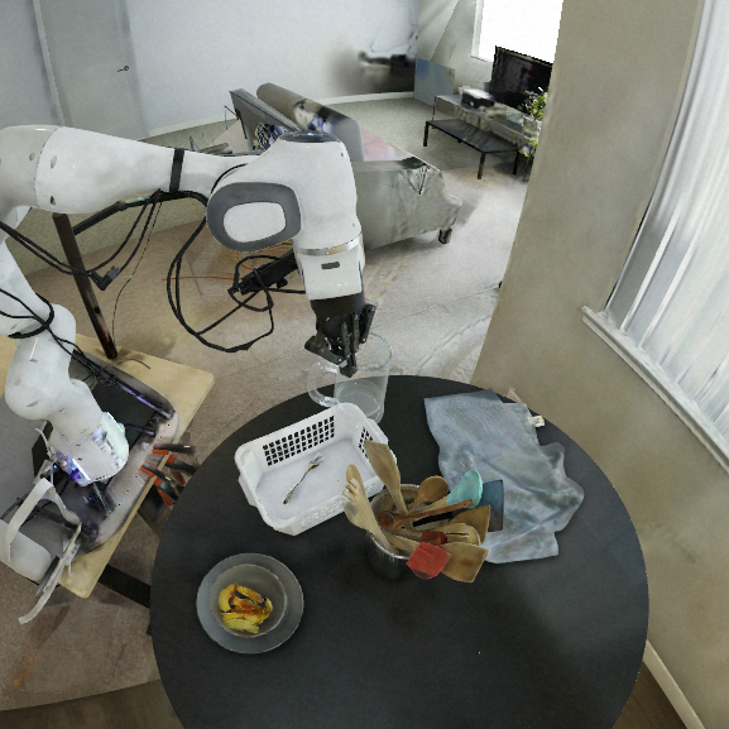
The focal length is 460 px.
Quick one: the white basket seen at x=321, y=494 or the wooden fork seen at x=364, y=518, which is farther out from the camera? white basket
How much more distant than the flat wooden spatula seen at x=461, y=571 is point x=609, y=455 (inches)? 28.1
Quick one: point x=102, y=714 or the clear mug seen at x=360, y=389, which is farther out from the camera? point x=102, y=714
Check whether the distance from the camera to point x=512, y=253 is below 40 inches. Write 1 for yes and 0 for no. 0
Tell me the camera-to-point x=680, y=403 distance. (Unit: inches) 39.1
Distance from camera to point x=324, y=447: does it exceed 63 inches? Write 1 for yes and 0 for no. 0
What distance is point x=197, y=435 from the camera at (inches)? 73.9
